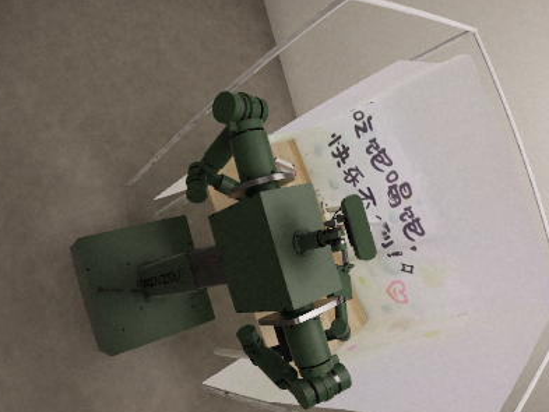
Estimate the true distance between the spot at (101, 386) and the spot at (175, 32). Measure in cm. Round it.

221 centimetres

Estimate the true distance between the spot at (42, 222) and the spot at (126, 48). Measure in cm. Round it.

118 centimetres

Estimate the true distance between the spot at (288, 102) and the spot at (246, 317). Measure in cm. Round it.

160 centimetres

Along the viewing direction, how far away is the spot at (42, 222) in cm? Round it.

195 centimetres

Checking: how far is the spot at (175, 32) from my camera right now in cm? Round it.

266 centimetres

Checking: how far is the spot at (126, 48) from my camera right now in cm? Round it.

242 centimetres

Depth estimate for the spot at (288, 102), please. Measure in cm. Round it.

312 centimetres

